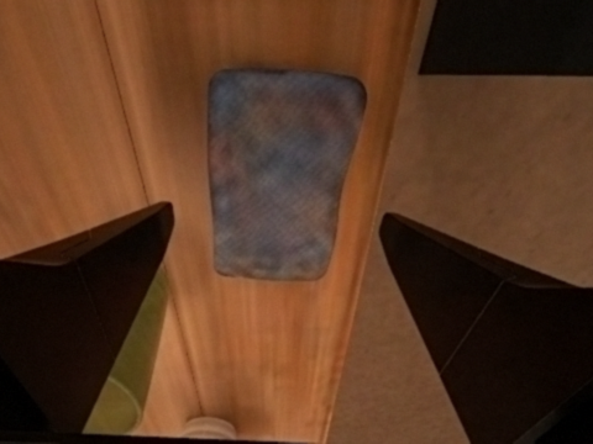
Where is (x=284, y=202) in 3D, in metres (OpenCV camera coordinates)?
(-0.007, -0.010, 0.131)

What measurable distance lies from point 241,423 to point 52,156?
315 millimetres

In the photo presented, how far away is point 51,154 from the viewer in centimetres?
13.0

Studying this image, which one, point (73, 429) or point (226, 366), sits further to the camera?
point (226, 366)

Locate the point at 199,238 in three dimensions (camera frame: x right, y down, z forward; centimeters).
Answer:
(-6.6, 1.1, 16.7)

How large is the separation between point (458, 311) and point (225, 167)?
0.100 m

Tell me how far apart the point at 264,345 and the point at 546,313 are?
0.204m

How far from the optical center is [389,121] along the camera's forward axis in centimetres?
14.5

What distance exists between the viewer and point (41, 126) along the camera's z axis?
0.122 metres

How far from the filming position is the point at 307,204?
0.435ft

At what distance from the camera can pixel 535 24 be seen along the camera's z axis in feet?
1.081

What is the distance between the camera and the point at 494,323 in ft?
0.226

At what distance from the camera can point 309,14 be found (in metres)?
0.117

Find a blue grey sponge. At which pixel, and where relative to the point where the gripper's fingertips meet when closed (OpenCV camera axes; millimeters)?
[256, 170], offset (-11, -23, 12)

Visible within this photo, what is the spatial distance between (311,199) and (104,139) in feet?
0.381

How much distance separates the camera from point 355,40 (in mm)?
125

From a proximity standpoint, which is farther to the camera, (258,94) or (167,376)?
(167,376)

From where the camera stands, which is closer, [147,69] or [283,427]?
[147,69]
